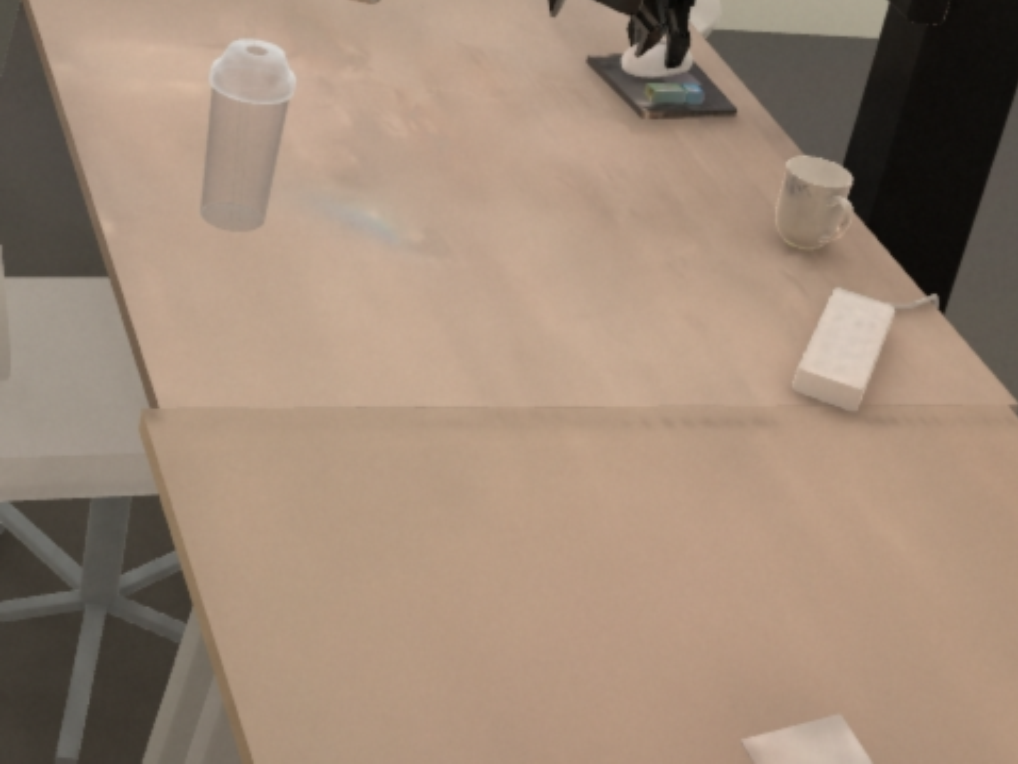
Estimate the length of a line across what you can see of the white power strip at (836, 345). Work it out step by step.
True size ≈ 8.0 cm
Opposite edges: (813, 336), (876, 361)
Size in pixels = √((876 - 813)² + (361 - 336)²) = 68 px
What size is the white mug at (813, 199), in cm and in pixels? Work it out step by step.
True size ≈ 12.1 cm
Opposite edges: (811, 248), (816, 157)
Size in pixels = √((816 - 811)² + (248 - 157)²) = 91 px
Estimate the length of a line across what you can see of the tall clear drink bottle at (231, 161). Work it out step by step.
True size ≈ 7.8 cm
Opposite edges: (204, 157), (274, 168)
Size in pixels = √((274 - 204)² + (168 - 157)²) = 71 px
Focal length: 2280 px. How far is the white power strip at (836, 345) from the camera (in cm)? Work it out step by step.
Distance = focal length · true size / size in pixels = 2280 · 8.0 / 68 = 268.2 cm
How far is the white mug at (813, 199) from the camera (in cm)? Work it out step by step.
Distance = focal length · true size / size in pixels = 2280 · 12.1 / 91 = 303.2 cm
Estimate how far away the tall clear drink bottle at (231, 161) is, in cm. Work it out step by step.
Distance = focal length · true size / size in pixels = 2280 · 7.8 / 71 = 250.5 cm
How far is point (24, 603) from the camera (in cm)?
298.3
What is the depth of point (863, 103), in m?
3.459
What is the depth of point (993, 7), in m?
3.289
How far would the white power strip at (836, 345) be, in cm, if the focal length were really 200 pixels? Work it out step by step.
Distance = focal length · true size / size in pixels = 200 · 8.0 / 68 = 23.5 cm
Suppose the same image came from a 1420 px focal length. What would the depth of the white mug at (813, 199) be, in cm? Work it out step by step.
Distance = focal length · true size / size in pixels = 1420 · 12.1 / 91 = 188.8 cm
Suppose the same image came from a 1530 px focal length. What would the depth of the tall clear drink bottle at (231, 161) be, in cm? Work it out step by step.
Distance = focal length · true size / size in pixels = 1530 · 7.8 / 71 = 168.1 cm
